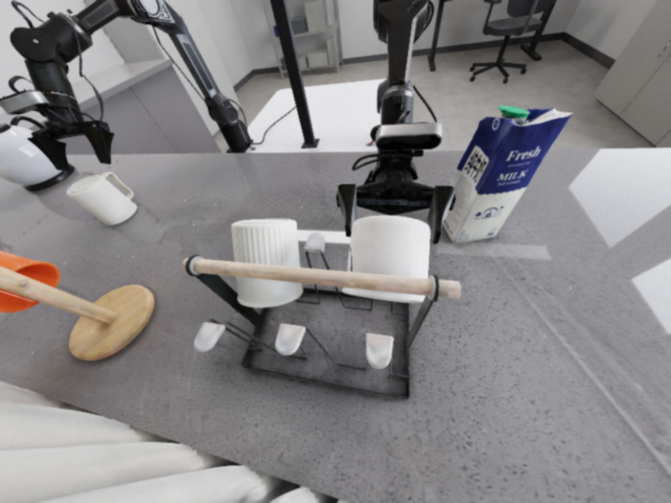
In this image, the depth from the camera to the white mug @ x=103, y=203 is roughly 52.3 cm.
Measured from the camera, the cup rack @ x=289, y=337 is 17.5 cm away.
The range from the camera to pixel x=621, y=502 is 20.5 cm.
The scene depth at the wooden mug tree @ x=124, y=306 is 39.4 cm.
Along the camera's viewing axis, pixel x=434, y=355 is 29.6 cm out.
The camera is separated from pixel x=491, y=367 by 28.0 cm.
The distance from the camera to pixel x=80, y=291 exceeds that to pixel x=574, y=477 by 22.9 cm.
